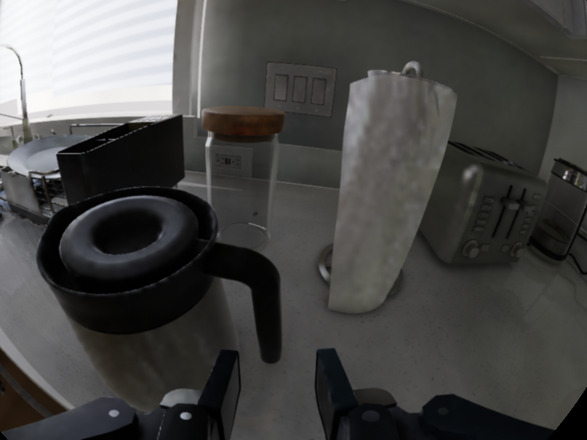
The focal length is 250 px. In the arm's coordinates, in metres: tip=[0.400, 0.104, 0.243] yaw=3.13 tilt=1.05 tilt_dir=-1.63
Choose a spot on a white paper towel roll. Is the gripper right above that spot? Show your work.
White paper towel roll: at (381, 237)
Spot straight below the gripper: (264, 433)
Error right in the picture ≈ 0.121 m
Error up in the picture ≈ 0.172 m
Picture right, in the arm's axes = (cos(yaw), sin(yaw)) = (cos(3.13), sin(3.13)) = (-1.000, 0.012)
Picture up, in the arm's axes = (-sin(yaw), cos(yaw)) = (-0.012, -1.000)
Move = error right × picture right + error up × picture up = 0.121 × (-1.000, 0.012) + 0.172 × (-0.012, -1.000) = (-0.123, -0.171) m
Target = tip + move = (0.400, 0.104) + (-0.123, -0.171) = (0.277, -0.067) m
Length of the move = √((-0.123)² + (-0.171)²) = 0.211 m
Lined up (within 0.02 m)? 0.211 ≥ 0.02, so no
